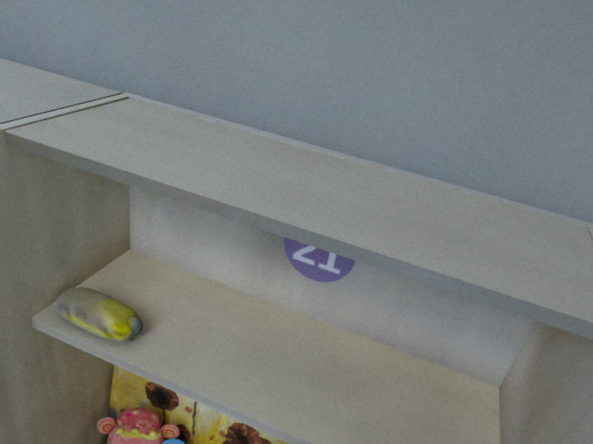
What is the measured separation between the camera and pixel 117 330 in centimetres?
72.3

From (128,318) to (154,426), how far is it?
1.189ft

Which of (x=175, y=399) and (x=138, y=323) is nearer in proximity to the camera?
(x=138, y=323)

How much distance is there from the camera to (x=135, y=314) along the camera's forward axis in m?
0.76

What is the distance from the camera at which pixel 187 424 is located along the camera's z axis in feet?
3.33

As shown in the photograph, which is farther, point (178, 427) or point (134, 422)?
point (178, 427)

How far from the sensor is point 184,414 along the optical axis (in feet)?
3.31

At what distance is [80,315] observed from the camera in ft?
2.42

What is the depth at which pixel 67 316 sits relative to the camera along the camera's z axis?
750mm

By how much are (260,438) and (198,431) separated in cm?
14.9

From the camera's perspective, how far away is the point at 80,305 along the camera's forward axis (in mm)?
745

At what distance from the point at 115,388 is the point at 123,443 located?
149 mm

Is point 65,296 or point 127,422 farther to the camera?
point 127,422

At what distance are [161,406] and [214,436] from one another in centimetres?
13.7

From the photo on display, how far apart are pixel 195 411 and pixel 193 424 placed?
0.04 m

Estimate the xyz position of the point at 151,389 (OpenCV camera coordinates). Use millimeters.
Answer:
(-321, 373, 1025)

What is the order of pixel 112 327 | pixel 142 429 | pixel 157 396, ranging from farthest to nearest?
pixel 157 396
pixel 142 429
pixel 112 327

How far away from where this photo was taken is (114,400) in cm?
107.2

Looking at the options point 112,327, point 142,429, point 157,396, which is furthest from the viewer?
point 157,396

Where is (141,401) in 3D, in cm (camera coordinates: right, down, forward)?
(-35.0, 40.7, 104.4)

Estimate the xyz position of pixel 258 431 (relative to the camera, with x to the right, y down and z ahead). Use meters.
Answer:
(-0.077, 0.432, 0.953)

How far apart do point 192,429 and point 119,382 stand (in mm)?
199

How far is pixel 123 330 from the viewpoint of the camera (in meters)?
0.72
